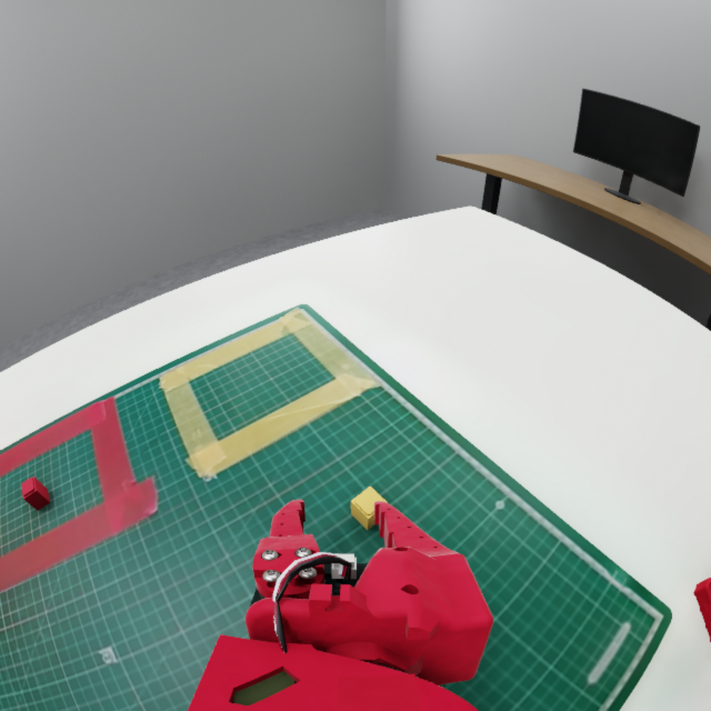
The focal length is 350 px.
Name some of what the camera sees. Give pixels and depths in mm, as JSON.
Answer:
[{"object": "red block", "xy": [31, 492], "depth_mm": 174}]

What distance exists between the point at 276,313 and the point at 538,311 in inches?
12.29

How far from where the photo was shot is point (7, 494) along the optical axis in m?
0.18

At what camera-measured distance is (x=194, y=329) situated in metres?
0.36

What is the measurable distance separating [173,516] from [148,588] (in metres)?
0.06

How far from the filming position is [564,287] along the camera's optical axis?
443mm

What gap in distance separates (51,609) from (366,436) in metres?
0.27

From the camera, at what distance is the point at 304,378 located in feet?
0.99

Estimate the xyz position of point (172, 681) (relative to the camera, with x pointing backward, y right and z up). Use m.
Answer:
(-0.116, -0.101, -0.181)

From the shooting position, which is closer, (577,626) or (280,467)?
(577,626)

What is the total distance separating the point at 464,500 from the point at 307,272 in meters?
0.34

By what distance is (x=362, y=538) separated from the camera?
0.20 meters

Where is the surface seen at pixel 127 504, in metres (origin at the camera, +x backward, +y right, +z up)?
(-0.201, -0.164, -0.107)

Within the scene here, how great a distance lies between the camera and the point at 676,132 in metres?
0.83

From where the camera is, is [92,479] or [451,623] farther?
[92,479]

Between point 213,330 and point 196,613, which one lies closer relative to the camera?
point 196,613

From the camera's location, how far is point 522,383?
11.78 inches

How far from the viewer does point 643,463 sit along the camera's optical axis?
22.2cm
